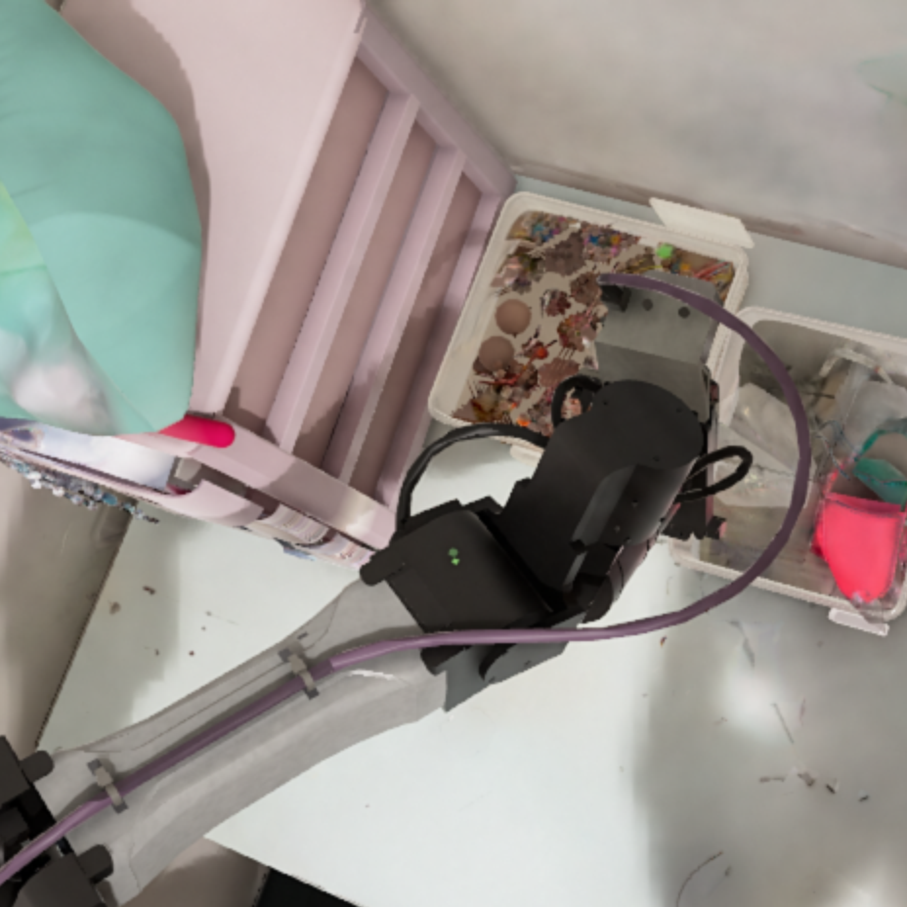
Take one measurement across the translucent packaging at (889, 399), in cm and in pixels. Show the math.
Physical size ≈ 4.6 cm
Opposite edges: (885, 429), (896, 351)
Apparent size = √((896 - 885)² + (429 - 351)²) = 79 px
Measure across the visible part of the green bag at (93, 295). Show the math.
Physical size ≈ 20.1 cm
Opposite edges: (93, 46), (93, 435)
Apparent size = 435 - 46 = 389 px
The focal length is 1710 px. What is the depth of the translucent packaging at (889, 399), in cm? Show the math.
Distance = focal length × physical size / apparent size = 1710 × 4.6 / 79 = 99.6 cm
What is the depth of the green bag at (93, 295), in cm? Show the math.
Distance = focal length × physical size / apparent size = 1710 × 20.1 / 389 = 88.4 cm
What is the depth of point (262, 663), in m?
0.773
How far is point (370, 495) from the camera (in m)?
1.120
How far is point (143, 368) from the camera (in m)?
0.847
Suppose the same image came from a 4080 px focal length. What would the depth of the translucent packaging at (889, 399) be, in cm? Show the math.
Distance = focal length × physical size / apparent size = 4080 × 4.6 / 79 = 237.6 cm
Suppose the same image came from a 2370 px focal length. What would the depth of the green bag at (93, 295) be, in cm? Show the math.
Distance = focal length × physical size / apparent size = 2370 × 20.1 / 389 = 122.5 cm
